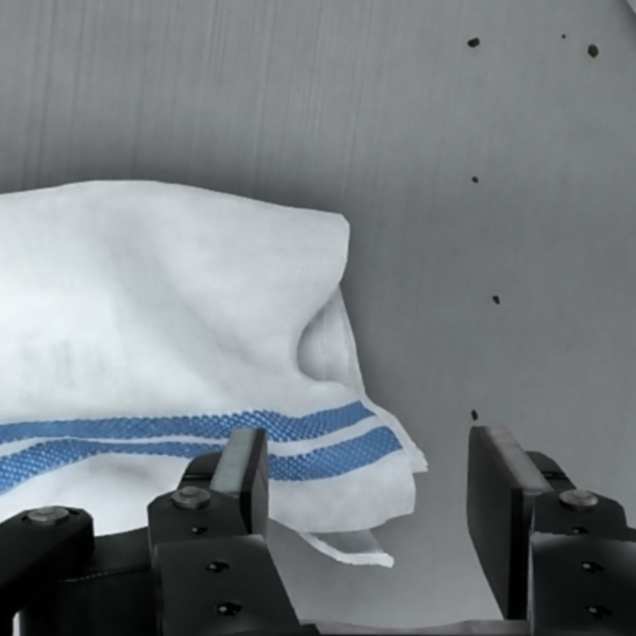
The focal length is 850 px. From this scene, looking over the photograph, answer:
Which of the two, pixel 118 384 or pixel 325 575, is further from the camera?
pixel 325 575

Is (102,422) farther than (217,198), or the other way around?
(217,198)

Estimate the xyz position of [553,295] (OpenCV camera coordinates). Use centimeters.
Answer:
(11.5, -1.1, 41.7)

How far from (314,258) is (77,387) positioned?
3.80 inches

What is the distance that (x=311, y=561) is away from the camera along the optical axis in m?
0.363

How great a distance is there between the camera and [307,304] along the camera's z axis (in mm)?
303

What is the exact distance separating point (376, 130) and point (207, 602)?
0.288 metres

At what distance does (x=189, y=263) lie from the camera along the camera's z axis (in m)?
0.271

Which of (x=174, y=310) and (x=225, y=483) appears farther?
(x=174, y=310)

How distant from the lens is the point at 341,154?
341 millimetres

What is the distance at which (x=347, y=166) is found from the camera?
344mm

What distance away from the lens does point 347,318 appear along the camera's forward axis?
0.341 m

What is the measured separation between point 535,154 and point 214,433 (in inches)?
8.73

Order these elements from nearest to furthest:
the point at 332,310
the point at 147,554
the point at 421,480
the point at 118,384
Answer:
the point at 147,554
the point at 118,384
the point at 332,310
the point at 421,480

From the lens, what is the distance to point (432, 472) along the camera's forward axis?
1.287 ft

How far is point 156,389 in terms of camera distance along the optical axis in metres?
0.246

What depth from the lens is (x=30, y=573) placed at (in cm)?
10.1

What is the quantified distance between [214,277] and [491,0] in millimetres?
191

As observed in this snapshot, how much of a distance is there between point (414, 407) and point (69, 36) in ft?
0.683

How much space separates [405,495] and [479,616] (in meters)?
0.172

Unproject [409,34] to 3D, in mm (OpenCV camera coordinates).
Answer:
(37, -116, 350)

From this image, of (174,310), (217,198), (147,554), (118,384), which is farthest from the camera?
(217,198)

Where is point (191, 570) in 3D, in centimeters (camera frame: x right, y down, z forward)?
(-1.3, 2.6, 8.9)
